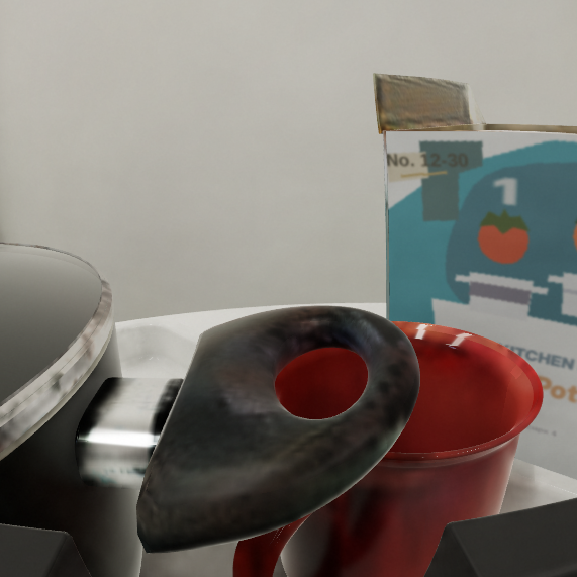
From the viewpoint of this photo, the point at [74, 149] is 79 cm away.
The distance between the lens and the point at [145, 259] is 81 cm.
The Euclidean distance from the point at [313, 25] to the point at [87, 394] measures 62 cm.
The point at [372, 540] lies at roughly 14 cm from the camera.
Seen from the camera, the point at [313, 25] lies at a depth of 61 cm.
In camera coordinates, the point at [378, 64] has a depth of 60 cm.
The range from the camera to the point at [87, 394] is 11 cm.
